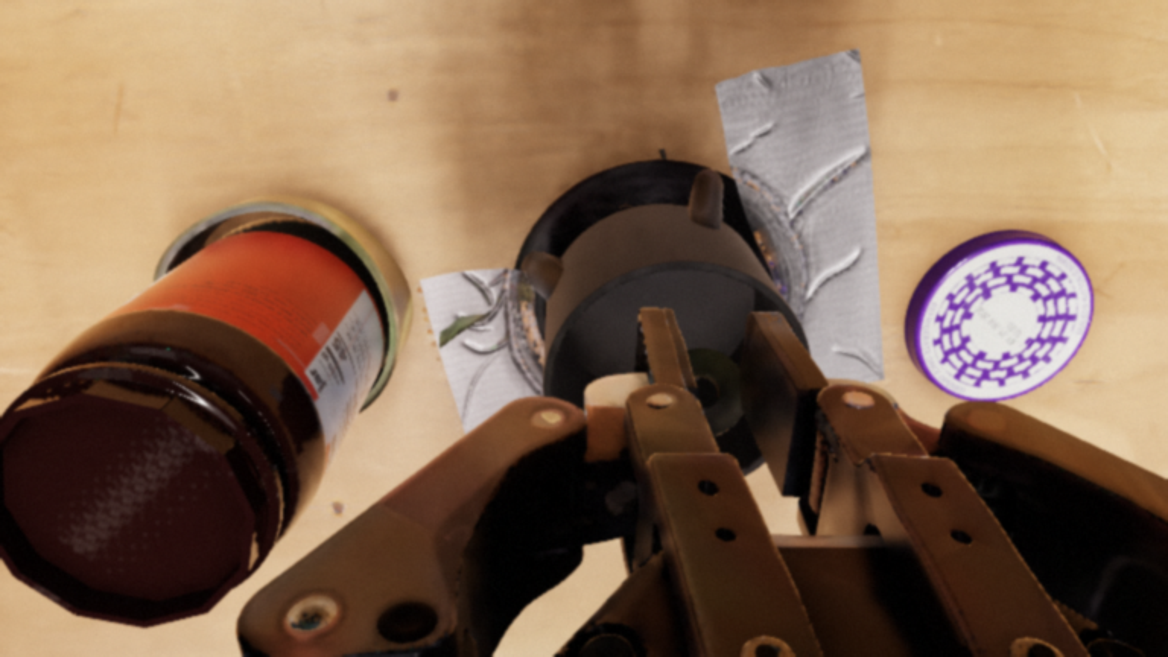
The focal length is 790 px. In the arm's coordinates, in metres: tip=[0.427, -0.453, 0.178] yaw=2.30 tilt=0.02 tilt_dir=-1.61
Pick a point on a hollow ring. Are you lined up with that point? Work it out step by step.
Hollow ring: pixel (397, 311)
Where the gripper would land: (652, 213)
Error right in the picture ~ -0.087 m
Error up in the picture ~ -0.031 m
Picture right, in the arm's axes = (cos(yaw), sin(yaw)) = (cos(2.30), sin(2.30)) = (-0.666, 0.746)
Picture up, in the arm's axes = (-sin(yaw), cos(yaw)) = (-0.746, -0.666)
Move = error right * picture right + error up * picture up = -0.087 * (-0.666, 0.746) + (-0.031) * (-0.746, -0.666) = (0.081, -0.044) m
Target = tip + move = (0.427, -0.453) + (0.081, -0.044) = (0.508, -0.497) m
Distance to move = sqrt(0.081**2 + (-0.044)**2) = 0.092 m
Lined up (within 0.02 m)? 0.092 >= 0.02, so no
